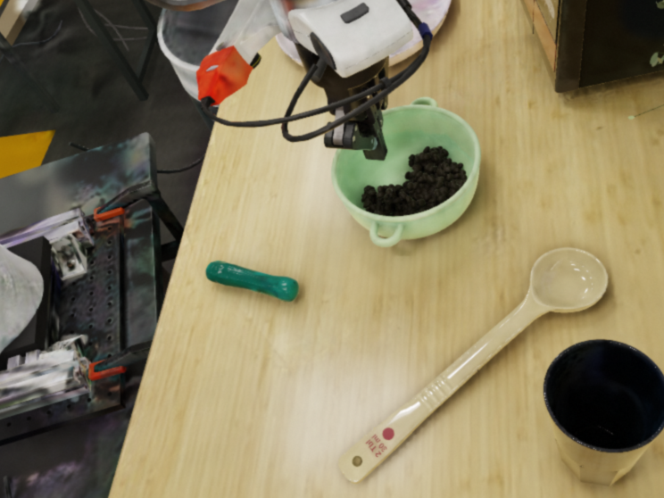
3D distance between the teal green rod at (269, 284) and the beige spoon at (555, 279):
280 millimeters
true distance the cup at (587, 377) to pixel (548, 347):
109 millimeters
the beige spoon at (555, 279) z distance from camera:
633 millimeters
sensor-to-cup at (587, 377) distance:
493 millimeters
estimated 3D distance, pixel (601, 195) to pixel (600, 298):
130 millimeters
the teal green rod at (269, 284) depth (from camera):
692 millimeters
